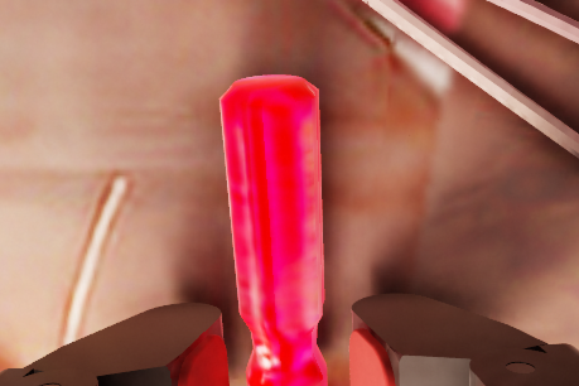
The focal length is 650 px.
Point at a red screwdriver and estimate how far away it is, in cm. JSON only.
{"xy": [284, 293], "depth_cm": 17.0}
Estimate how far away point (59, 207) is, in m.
0.19
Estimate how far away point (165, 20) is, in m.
0.17
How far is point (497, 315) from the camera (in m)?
0.20
